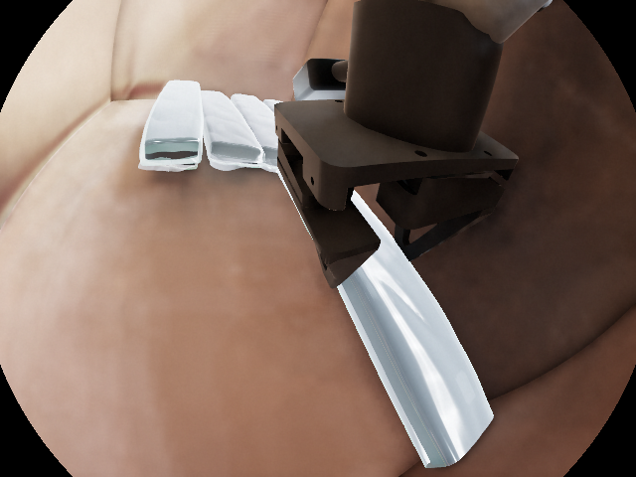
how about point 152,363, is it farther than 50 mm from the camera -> yes
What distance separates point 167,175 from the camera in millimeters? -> approx. 182 mm
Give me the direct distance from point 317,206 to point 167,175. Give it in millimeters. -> approx. 176 mm
